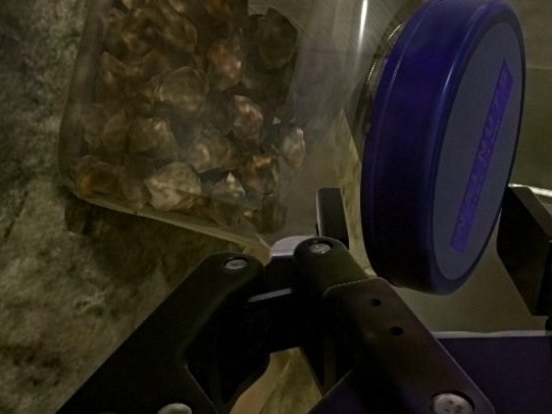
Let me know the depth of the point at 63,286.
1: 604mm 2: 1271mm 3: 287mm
3

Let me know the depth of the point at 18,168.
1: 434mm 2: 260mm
2

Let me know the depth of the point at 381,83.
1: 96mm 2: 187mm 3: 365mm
2

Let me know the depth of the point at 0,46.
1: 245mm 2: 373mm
1

